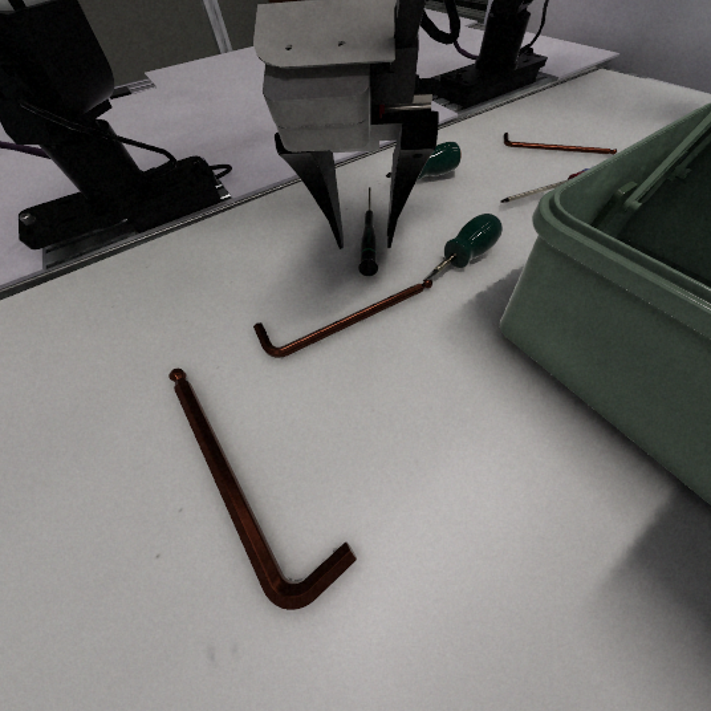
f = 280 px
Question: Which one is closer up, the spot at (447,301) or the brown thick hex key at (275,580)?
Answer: The brown thick hex key at (275,580).

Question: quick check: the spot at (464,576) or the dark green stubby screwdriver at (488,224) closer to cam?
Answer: The spot at (464,576).

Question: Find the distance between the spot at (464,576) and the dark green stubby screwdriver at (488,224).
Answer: 267 millimetres.

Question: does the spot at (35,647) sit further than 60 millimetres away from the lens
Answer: Yes.

